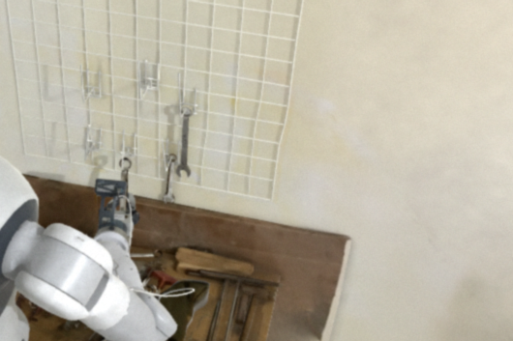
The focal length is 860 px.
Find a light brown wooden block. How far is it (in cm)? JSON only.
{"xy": [207, 261], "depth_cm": 214.7}
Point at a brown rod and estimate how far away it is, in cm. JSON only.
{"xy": [242, 340], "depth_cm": 201.2}
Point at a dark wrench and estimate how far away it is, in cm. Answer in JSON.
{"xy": [183, 165], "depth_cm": 201.4}
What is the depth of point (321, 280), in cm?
220.7
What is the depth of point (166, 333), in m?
1.536
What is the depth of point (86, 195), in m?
2.177
